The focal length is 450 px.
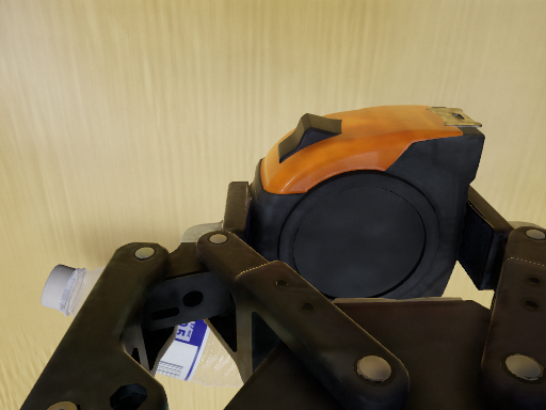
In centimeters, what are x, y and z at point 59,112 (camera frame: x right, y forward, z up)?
(-12.1, 25.7, 5.2)

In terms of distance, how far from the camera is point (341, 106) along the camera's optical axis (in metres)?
0.255

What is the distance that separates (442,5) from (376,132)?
0.138m

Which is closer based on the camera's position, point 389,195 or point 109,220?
point 389,195

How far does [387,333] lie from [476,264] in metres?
0.064

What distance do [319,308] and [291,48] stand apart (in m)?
0.184

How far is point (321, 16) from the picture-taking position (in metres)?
0.234

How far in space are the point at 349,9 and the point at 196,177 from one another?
0.127 meters

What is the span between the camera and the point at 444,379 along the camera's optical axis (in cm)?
8.1

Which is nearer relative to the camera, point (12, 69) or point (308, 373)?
point (308, 373)

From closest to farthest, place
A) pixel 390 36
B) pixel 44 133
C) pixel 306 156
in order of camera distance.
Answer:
1. pixel 306 156
2. pixel 390 36
3. pixel 44 133

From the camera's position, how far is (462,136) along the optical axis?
0.429ft

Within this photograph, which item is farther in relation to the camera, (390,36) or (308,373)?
(390,36)

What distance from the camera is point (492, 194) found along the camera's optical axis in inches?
11.05

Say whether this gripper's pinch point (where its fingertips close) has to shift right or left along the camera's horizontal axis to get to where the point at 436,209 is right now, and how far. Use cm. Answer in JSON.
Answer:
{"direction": "right", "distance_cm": 2.3}

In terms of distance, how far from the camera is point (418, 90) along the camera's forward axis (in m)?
0.251

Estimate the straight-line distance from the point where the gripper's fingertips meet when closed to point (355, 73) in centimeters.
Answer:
10.2

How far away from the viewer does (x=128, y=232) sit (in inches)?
11.54

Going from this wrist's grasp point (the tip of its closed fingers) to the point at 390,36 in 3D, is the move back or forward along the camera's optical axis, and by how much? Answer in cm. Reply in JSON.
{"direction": "forward", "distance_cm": 6.5}

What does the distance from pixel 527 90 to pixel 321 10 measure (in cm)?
12.3

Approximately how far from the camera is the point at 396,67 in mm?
246

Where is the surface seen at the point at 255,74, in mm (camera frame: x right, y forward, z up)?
(-10, 247, 71)

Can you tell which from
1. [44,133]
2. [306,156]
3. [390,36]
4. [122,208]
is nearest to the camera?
[306,156]

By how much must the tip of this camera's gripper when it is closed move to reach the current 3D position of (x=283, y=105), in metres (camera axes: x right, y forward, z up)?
(-0.021, 0.082, 0.052)

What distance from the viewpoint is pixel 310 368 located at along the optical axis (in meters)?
0.081

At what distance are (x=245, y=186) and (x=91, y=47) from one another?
0.145 m

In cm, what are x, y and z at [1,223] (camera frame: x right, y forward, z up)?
(-17.4, 29.0, -1.2)
